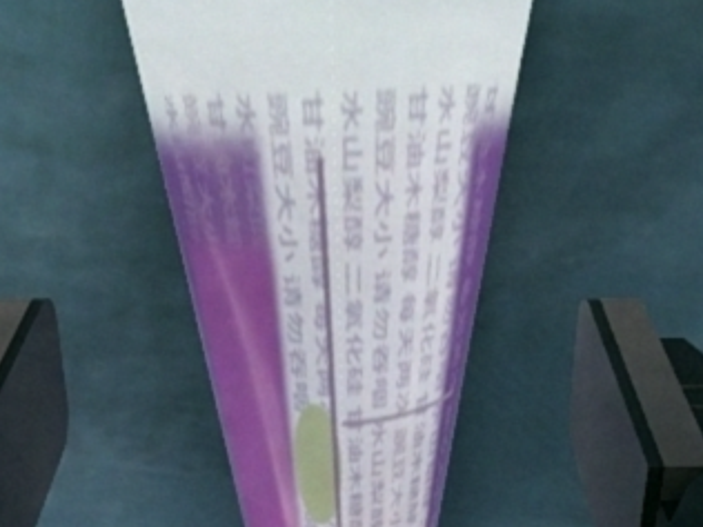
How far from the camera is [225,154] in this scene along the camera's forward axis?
0.17 metres

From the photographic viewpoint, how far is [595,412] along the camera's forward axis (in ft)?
0.47

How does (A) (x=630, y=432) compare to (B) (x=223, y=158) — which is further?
(B) (x=223, y=158)

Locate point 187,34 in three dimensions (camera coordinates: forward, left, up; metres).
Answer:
(0.157, 0.021, 0.029)

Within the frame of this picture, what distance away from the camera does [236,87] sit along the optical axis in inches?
6.34

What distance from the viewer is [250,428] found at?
0.643 feet

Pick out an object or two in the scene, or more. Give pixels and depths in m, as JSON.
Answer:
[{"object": "toothpaste tube", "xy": [339, 223], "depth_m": 0.172}]

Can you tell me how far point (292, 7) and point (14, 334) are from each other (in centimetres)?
5.3

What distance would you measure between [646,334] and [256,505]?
0.299 ft

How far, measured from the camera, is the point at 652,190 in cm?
19.1

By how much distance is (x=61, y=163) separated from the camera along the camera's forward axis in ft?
0.62

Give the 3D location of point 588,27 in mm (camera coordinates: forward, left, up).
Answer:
(170, -33, 33)

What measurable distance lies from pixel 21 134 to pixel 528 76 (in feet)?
0.25

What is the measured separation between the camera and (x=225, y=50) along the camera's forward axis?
0.519 feet

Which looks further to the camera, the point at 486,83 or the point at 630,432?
the point at 486,83

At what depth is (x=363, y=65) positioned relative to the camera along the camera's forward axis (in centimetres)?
16.0
